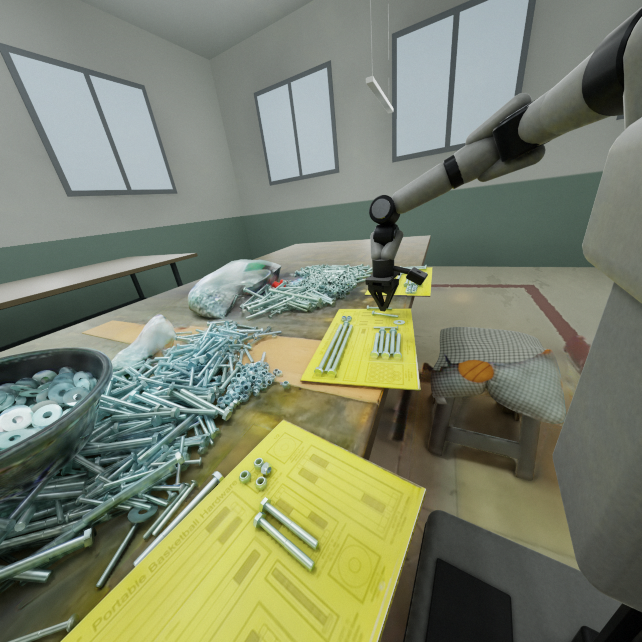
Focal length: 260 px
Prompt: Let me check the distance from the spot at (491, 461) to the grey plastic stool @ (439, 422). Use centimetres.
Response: 26.9 cm

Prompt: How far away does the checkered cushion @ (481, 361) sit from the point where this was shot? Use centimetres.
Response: 92.8 cm

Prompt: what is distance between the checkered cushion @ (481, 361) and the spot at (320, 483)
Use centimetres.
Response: 84.5 cm

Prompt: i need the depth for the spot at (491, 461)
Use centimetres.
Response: 106.4 cm

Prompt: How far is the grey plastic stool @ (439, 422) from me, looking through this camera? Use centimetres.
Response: 105.8 cm

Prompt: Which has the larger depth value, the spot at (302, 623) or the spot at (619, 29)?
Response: The spot at (619, 29)

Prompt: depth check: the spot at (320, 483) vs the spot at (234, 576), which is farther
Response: The spot at (320, 483)

